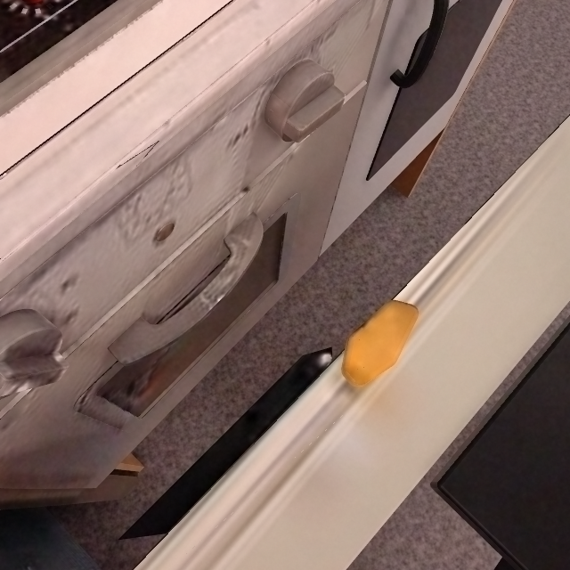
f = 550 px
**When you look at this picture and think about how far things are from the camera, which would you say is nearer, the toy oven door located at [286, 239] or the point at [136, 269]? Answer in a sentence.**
Out of the toy oven door located at [286, 239] and the point at [136, 269], closest to the camera is the point at [136, 269].

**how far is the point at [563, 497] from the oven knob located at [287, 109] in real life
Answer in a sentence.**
Taking depth into account, the oven knob located at [287, 109] and the point at [563, 497] are 0.202 m apart.

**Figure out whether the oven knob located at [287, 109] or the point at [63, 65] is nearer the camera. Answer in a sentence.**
Between the oven knob located at [287, 109] and the point at [63, 65], the nearer to the camera turns out to be the point at [63, 65].

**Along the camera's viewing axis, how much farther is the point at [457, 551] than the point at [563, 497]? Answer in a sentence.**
Compared with the point at [563, 497], the point at [457, 551] is farther from the lens by 0.605 m.

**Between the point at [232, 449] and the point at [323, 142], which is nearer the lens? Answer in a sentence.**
Comparing the point at [323, 142] and the point at [232, 449], the smaller distance from the camera belongs to the point at [232, 449].

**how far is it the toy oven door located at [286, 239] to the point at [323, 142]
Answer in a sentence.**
The distance separating the toy oven door located at [286, 239] and the point at [323, 142] is roughly 0.111 m.

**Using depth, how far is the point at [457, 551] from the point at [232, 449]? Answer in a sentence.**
In the real scene, the point at [457, 551] and the point at [232, 449] are separated by 0.716 m, point to point.

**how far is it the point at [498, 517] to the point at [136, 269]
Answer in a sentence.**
The straight-line distance between the point at [498, 517] and the point at [136, 269] is 0.211 m.

